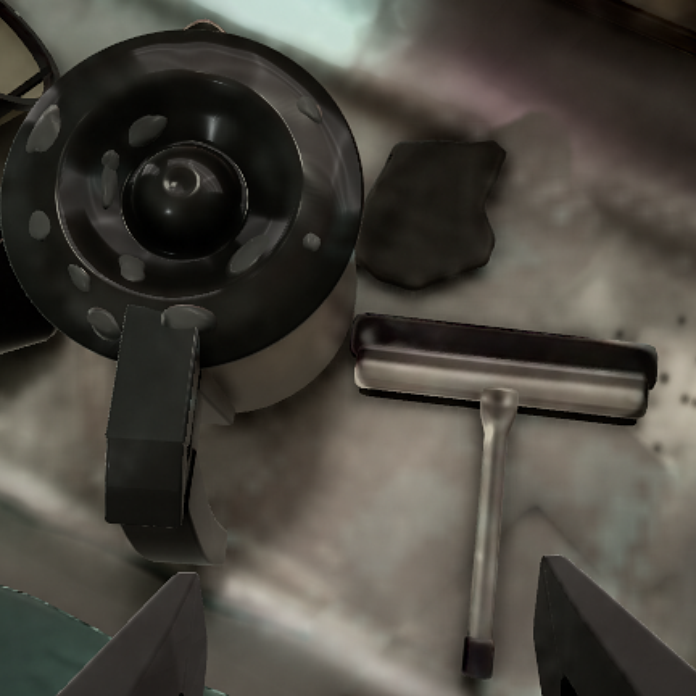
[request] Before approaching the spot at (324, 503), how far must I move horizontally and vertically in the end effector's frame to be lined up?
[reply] 16 millimetres to the left, 180 millimetres down.
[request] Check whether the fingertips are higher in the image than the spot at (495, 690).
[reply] Yes.
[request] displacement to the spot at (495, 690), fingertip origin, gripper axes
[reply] 63 millimetres to the right, 242 millimetres down, 192 millimetres forward.
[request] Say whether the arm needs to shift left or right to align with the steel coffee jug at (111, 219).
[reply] Left.
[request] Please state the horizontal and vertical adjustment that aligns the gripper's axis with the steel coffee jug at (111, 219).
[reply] 90 millimetres to the left, 26 millimetres down.
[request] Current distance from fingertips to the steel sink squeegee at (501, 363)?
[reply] Approximately 316 millimetres.
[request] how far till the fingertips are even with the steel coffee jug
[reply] Approximately 221 millimetres.
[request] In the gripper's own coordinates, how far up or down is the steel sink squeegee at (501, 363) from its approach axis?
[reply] 122 millimetres down.
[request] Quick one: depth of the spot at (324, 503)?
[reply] Approximately 420 millimetres.
